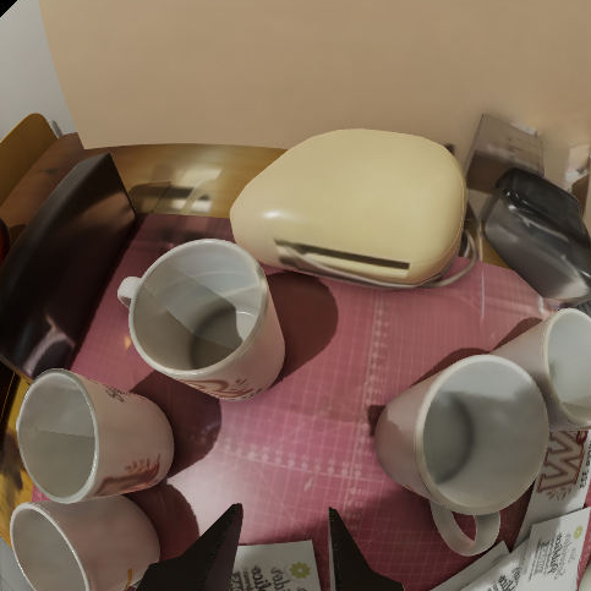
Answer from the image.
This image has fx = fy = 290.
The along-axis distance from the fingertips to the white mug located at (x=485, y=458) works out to 9 cm.
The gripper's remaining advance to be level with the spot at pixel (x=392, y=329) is 17 cm.
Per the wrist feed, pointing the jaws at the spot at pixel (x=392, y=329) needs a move up.
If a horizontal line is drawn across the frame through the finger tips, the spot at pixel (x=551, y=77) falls above it.
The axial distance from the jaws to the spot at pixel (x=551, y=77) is 12 cm.
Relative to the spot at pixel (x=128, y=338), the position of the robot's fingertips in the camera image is lower.
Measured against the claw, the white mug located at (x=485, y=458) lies right.
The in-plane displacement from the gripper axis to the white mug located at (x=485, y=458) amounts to 13 cm to the right and 5 cm down.
